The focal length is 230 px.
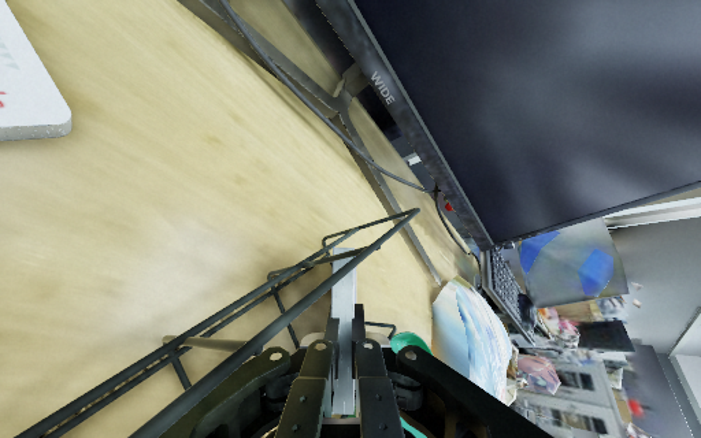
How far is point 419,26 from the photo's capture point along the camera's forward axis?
199mm

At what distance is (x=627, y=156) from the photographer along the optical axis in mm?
279

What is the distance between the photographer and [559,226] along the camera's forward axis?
37.5 centimetres

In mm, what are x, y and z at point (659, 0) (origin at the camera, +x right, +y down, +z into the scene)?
(241, -170, 180)

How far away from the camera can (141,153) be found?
0.138 metres

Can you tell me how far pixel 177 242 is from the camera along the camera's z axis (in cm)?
14.1

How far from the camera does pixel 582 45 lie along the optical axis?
0.665 ft

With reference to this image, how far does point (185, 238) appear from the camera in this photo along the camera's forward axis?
14.5 centimetres

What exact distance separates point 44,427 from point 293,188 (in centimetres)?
18.0

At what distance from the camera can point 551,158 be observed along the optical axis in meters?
0.286

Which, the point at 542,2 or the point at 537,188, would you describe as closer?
the point at 542,2

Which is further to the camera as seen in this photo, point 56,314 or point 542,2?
point 542,2

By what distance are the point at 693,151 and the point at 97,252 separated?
0.558m

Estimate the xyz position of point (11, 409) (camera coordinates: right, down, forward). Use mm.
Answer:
(-132, 74, 90)

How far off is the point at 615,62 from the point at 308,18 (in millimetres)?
721

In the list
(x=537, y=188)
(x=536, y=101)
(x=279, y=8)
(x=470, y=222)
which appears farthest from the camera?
(x=470, y=222)

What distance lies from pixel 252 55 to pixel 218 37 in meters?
0.027
